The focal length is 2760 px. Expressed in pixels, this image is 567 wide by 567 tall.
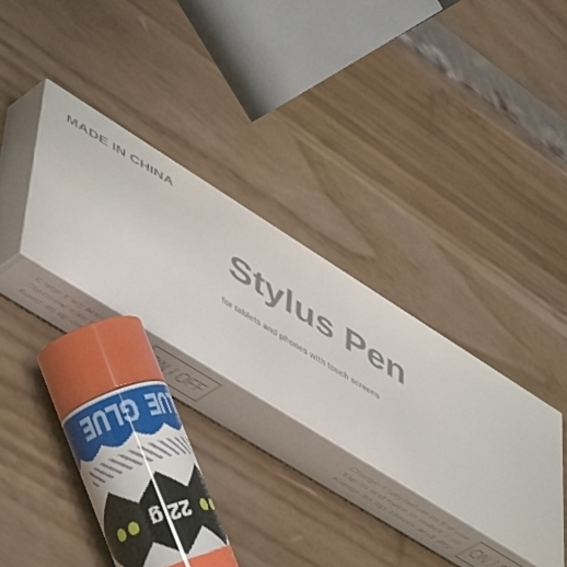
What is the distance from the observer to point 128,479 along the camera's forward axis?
636 millimetres

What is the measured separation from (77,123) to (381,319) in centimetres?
10.7

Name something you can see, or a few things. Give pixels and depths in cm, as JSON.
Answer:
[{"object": "white flat box", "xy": [397, 434], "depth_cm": 72.3}]

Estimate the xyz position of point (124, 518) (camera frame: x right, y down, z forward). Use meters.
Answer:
(-0.037, 0.054, 0.636)

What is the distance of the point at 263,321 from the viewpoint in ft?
2.311

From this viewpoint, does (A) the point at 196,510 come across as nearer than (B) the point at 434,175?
Yes

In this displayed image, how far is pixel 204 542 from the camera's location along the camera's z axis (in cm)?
63.4

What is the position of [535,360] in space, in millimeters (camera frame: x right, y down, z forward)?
(75, 23, 815)

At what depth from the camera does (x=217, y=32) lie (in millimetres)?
289

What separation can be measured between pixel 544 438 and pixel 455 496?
51mm

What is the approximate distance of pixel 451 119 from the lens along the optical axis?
84.3cm

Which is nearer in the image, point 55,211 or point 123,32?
point 55,211

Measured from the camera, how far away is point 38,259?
25.76 inches

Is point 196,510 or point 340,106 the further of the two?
point 340,106

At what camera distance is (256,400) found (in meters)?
0.690

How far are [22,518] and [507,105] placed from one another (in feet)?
0.953

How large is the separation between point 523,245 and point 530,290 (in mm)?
16

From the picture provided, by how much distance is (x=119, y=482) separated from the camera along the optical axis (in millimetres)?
637
